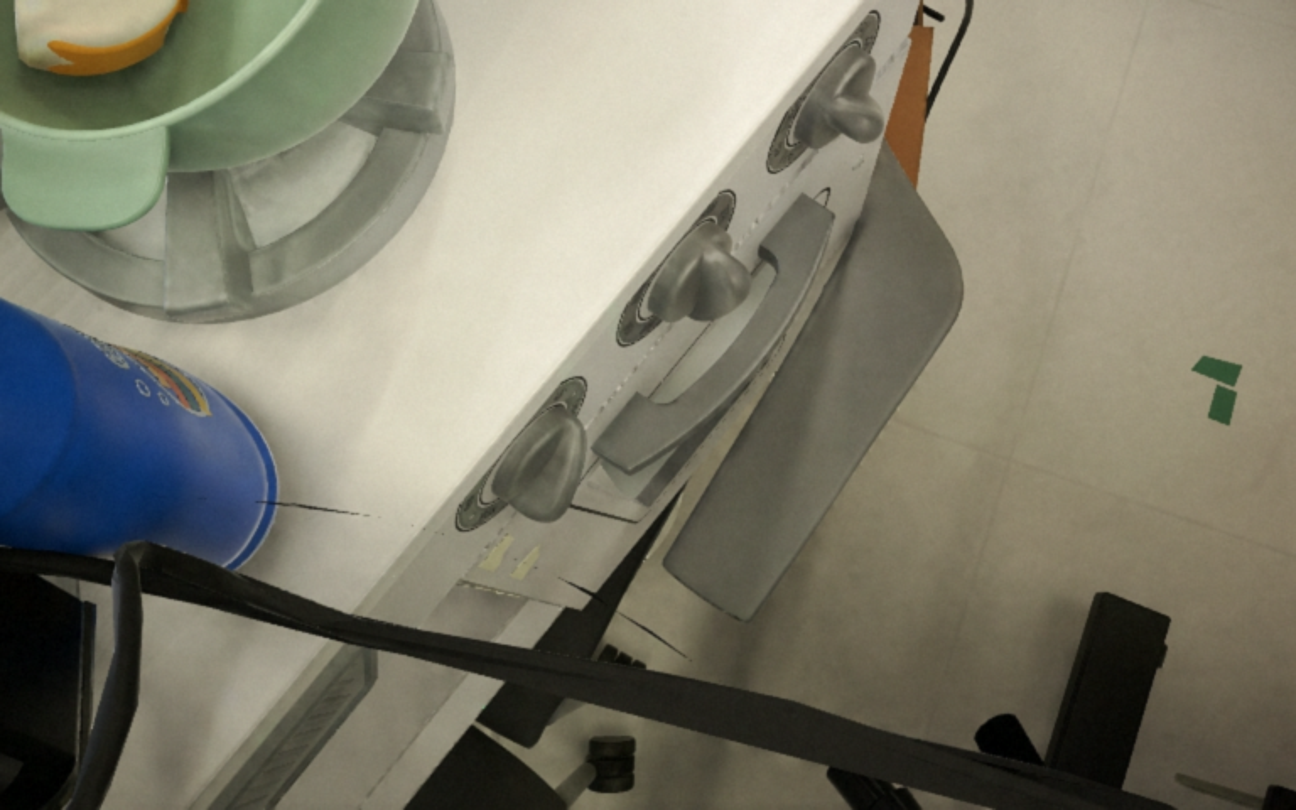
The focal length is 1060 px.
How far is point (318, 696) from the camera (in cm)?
29.1
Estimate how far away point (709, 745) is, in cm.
110.1
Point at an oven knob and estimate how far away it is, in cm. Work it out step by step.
Pixel: (696, 286)
Edges: (665, 320), (730, 254)
Size in the image = √((730 - 665)² + (320 - 254)²) = 93 px
Real size ≈ 2.9 cm
Depth = focal length · real size / size in the image = 1060 · 2.9 / 93 = 33.1 cm
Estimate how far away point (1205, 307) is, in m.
1.177
